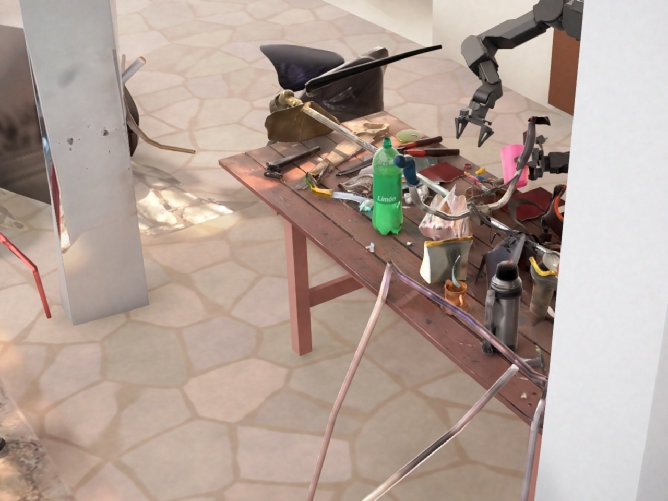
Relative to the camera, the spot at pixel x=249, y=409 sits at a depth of 13.3 ft.
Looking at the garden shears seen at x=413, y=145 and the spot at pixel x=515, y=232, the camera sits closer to the spot at pixel x=515, y=232.
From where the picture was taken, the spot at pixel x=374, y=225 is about 11.9 ft away.
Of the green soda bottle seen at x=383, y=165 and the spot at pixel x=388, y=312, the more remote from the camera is the spot at pixel x=388, y=312.
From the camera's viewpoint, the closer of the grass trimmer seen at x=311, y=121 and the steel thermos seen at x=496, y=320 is the steel thermos.
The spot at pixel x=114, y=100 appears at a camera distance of 13.9 ft.
